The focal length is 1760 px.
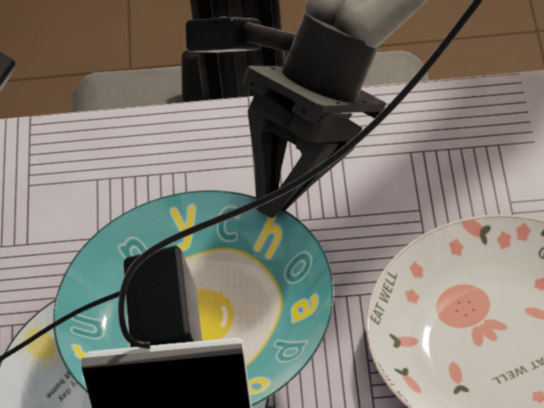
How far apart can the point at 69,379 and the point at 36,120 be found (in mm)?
266

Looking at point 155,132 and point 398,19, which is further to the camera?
point 155,132

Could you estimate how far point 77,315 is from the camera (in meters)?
1.239

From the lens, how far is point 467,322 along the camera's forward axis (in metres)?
1.286

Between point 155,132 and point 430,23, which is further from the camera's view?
point 430,23

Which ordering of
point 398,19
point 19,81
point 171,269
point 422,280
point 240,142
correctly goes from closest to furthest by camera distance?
1. point 171,269
2. point 398,19
3. point 422,280
4. point 240,142
5. point 19,81

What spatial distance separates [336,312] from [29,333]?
0.745 ft

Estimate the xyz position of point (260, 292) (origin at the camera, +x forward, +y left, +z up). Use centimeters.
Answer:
(124.9, 0.8, -6.3)

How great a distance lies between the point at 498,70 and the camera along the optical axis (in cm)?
253.7

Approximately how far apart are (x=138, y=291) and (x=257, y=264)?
283 millimetres

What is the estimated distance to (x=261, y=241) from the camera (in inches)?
49.88

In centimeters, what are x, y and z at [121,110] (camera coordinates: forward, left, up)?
(145.0, 12.4, 7.7)

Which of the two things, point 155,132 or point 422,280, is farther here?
point 155,132

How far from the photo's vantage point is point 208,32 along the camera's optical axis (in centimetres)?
125.7

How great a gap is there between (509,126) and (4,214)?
0.409 meters

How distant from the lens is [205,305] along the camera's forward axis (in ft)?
4.095

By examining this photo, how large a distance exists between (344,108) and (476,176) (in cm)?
21.0

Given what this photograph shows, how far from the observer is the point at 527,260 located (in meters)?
1.310

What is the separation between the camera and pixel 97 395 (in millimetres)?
965

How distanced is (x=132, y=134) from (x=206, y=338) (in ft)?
0.856

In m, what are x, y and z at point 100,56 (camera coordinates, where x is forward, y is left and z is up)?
(2.605, 0.254, 0.219)

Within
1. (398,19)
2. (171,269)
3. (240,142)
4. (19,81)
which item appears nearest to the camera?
(171,269)

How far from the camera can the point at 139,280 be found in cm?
99.3
